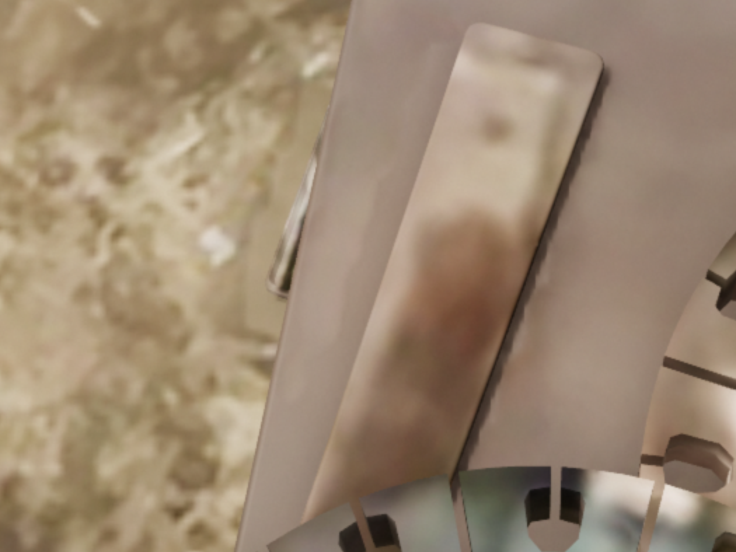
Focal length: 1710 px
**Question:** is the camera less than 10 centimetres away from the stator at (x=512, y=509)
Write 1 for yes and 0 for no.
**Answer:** 0

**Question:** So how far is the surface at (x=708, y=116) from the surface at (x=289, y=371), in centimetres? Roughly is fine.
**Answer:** 9

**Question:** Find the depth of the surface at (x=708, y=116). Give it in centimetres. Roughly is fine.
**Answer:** 30

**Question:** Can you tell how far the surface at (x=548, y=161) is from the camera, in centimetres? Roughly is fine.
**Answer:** 30

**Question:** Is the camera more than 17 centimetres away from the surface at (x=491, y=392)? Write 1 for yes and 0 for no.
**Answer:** 1

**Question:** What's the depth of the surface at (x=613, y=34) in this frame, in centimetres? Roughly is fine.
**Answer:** 31

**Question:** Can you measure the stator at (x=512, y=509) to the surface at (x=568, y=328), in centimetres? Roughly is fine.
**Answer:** 7

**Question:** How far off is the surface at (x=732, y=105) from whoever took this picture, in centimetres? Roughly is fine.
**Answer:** 30

